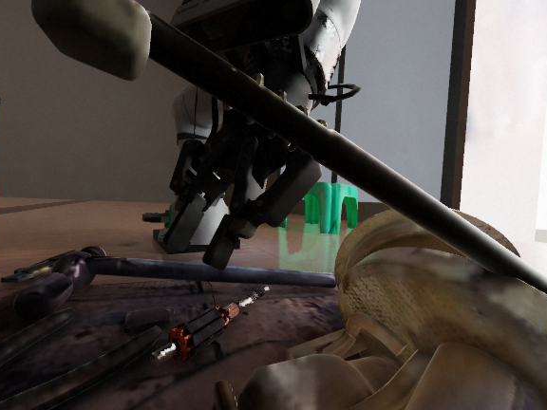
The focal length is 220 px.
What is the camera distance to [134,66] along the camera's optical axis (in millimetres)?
38

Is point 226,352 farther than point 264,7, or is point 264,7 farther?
point 226,352

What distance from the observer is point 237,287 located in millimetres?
283

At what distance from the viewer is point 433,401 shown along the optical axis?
7.1cm

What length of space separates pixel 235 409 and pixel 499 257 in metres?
0.10

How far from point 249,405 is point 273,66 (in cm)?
21.4

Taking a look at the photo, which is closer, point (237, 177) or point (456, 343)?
point (456, 343)

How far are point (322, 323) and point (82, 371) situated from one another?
7.33 inches

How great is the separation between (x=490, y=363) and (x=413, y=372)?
0.02 meters

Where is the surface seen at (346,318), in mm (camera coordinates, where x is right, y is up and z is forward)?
(41, -68, 138)

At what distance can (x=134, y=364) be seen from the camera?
13.6 centimetres

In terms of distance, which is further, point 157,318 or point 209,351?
point 157,318

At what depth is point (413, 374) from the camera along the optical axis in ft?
0.30

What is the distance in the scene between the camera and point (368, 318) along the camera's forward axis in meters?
0.11

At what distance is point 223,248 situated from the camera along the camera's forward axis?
0.15 metres

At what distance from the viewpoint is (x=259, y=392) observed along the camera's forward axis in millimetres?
82

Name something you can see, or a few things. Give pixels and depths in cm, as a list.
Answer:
- black handled pliers (45,393): 9.6 cm
- green plastic stool (322,198): 95.6 cm
- ball peen hammer (33,305): 15.7 cm
- motor armature (197,333): 14.6 cm

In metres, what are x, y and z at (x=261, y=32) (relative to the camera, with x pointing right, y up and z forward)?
(-0.010, 0.113, 0.145)
